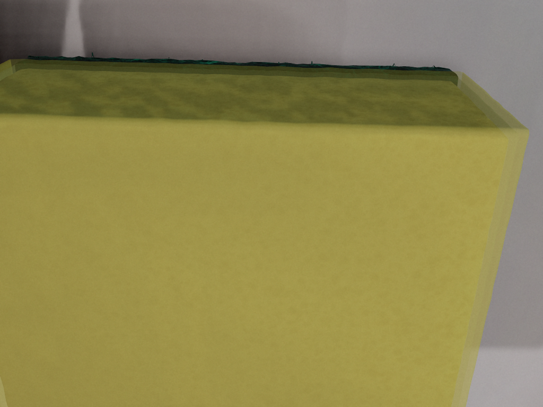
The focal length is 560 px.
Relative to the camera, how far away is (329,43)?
0.363 ft

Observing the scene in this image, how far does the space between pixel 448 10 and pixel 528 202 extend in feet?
0.157

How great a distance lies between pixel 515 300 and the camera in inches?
5.45

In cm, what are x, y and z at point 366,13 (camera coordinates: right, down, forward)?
(1.8, -3.7, 10.8)

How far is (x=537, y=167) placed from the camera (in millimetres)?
122

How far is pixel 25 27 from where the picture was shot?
0.363 ft

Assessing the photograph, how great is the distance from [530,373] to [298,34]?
109 mm

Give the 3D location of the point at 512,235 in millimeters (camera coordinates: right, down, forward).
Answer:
(56, 7, 130)

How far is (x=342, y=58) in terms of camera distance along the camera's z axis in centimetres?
11.2

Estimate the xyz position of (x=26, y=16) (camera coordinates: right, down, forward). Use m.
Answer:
(-0.048, -0.037, 0.110)

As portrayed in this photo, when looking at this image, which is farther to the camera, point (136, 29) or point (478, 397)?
point (478, 397)

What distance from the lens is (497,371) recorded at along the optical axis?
14.9cm

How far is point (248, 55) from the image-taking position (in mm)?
112

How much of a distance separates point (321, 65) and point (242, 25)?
0.093ft

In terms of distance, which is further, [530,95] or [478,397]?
[478,397]

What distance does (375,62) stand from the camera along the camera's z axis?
112 mm

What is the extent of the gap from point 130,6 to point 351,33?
43 mm

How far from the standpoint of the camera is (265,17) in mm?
109
